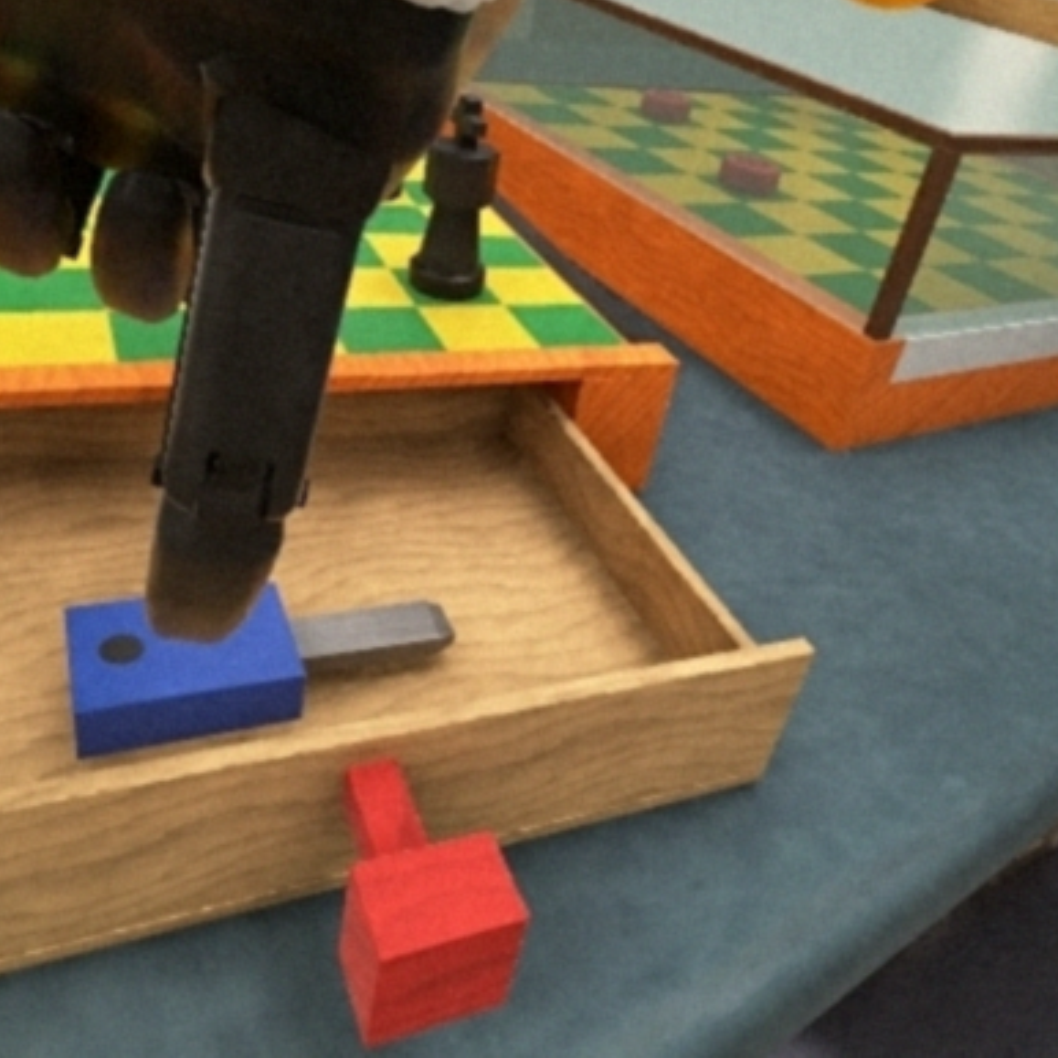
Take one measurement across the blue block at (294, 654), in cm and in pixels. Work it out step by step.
Physical size ≈ 7.3 cm
Edge pixels: (71, 683), (454, 635)
Apparent size = √((454 − 71)² + (683 − 635)²) = 386 px
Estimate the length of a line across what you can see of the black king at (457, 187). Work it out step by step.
Physical size ≈ 5.4 cm
Edge pixels: (443, 300), (469, 93)
Apparent size = √((469 − 443)² + (300 − 93)²) = 209 px
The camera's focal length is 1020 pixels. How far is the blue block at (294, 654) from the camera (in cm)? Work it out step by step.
Distance = focal length × physical size / apparent size = 1020 × 7.3 / 386 = 19.3 cm
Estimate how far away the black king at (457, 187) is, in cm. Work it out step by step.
Distance = focal length × physical size / apparent size = 1020 × 5.4 / 209 = 26.4 cm
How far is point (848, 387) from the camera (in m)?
0.330
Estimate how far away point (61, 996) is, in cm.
15.2
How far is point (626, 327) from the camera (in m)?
0.290
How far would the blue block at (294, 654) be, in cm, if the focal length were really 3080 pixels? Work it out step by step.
Distance = focal length × physical size / apparent size = 3080 × 7.3 / 386 = 58.2 cm
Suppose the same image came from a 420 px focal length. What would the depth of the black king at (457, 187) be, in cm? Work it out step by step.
Distance = focal length × physical size / apparent size = 420 × 5.4 / 209 = 10.9 cm
